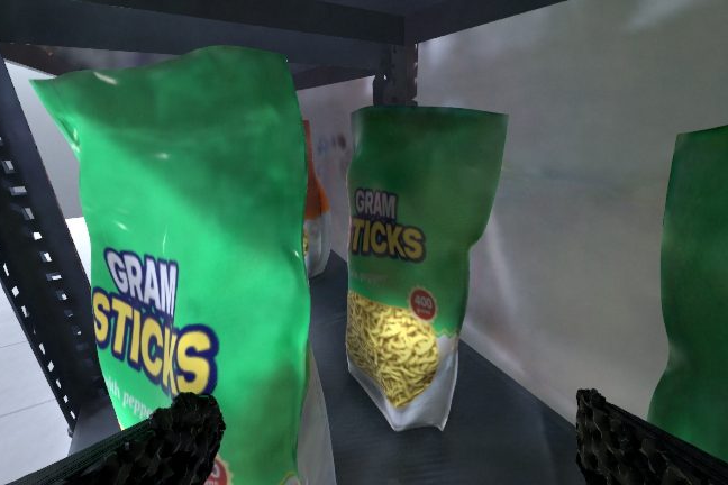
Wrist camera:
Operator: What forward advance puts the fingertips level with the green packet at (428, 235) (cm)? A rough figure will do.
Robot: approx. 16 centimeters
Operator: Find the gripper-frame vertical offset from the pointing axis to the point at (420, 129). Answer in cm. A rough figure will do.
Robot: up by 7 centimeters
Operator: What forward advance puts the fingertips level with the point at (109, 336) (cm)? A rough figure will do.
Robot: approx. 8 centimeters
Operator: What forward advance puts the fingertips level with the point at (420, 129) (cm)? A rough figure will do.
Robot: approx. 18 centimeters
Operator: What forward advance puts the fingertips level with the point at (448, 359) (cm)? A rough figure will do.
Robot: approx. 16 centimeters
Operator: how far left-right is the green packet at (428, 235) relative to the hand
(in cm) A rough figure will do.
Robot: right by 2 centimeters
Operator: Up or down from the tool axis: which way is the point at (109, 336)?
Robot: down
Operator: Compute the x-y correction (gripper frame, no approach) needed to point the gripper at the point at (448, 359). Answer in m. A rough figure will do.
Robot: right by 0.04 meters; down by 0.10 meters
